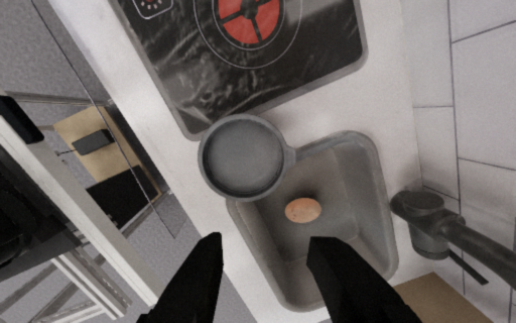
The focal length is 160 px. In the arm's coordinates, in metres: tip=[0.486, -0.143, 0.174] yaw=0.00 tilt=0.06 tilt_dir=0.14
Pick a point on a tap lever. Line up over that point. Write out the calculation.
Tap lever: pixel (467, 268)
Going straight down, the gripper lands at: (256, 177)
Error right in the image ≈ 0.214 m
Error up in the image ≈ -0.081 m
Image right, in the arm's axes = (cos(yaw), sin(yaw)) = (cos(0.00), sin(0.00)) = (1.000, 0.000)
Image up, in the arm's axes = (-sin(yaw), cos(yaw)) = (0.000, 1.000)
Move = error right * image right + error up * image up = 0.214 * (1.000, 0.000) + (-0.081) * (0.000, 1.000) = (0.214, -0.081) m
Goal = tip + move = (0.486, -0.143) + (0.214, -0.081) = (0.700, -0.224) m
Distance to move = sqrt(0.214^2 + (-0.081)^2) = 0.229 m
Lined up before moving (within 0.02 m)? 0.229 >= 0.02, so no
